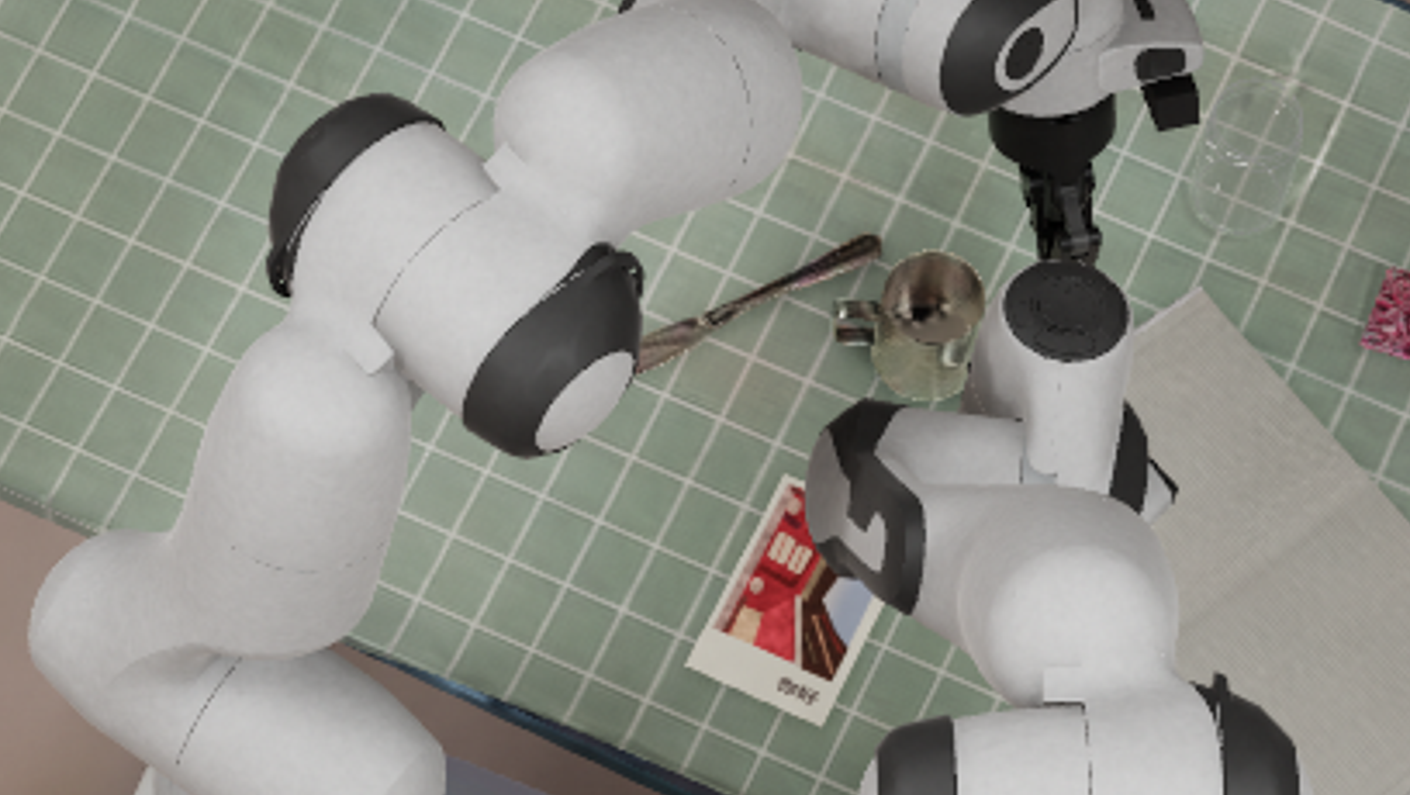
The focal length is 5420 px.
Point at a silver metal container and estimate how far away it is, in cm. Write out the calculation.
Pixel: (952, 309)
Edge pixels: (888, 275), (956, 389)
Span in pixels = √((956 - 888)² + (389 - 275)²) = 133 px
Actual span ≈ 8.6 cm
Distance = focal length · actual span / span in pixels = 5420 · 8.6 / 133 = 350.5 cm
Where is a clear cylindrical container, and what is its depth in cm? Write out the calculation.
Pixel: (1225, 171)
Edge pixels: (1199, 144), (1295, 168)
Span in pixels = √((1295 - 1199)² + (168 - 144)²) = 99 px
Actual span ≈ 6.1 cm
Distance = focal length · actual span / span in pixels = 5420 · 6.1 / 99 = 334.0 cm
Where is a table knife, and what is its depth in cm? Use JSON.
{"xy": [851, 254], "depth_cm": 347.3}
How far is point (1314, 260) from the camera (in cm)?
347.6
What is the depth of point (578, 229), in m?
2.77
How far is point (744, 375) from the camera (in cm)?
344.6
